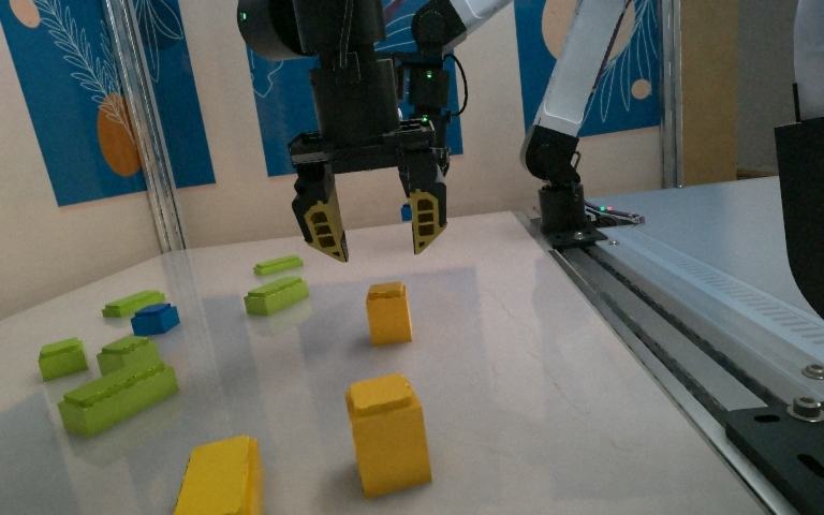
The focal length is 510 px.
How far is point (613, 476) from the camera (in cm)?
22.3
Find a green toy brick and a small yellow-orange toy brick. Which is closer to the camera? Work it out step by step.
Green toy brick: pixel (284, 261), depth ≈ 73.1 cm
Small yellow-orange toy brick: pixel (376, 410), depth ≈ 22.5 cm
Depths: 22.5 < 73.1
Closer to the camera: small yellow-orange toy brick
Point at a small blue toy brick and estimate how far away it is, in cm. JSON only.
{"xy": [163, 318], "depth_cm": 51.2}
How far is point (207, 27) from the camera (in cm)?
101.7
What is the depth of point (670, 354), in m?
0.330
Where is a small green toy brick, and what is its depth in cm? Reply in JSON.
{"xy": [57, 355], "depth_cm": 42.6}
